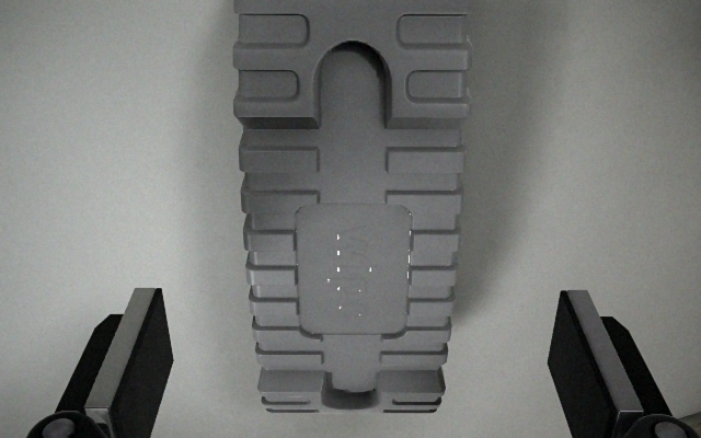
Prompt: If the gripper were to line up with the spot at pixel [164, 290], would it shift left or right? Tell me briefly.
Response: My answer: left.

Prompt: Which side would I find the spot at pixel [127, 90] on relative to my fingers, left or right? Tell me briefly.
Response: Pretty sure it's left.

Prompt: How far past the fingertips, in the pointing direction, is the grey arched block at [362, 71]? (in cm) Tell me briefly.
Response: About 1.5 cm along the axis.

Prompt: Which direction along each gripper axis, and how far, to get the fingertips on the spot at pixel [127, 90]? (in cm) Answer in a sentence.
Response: Move the gripper 6.7 cm to the left, 3.1 cm up and 5.4 cm forward.

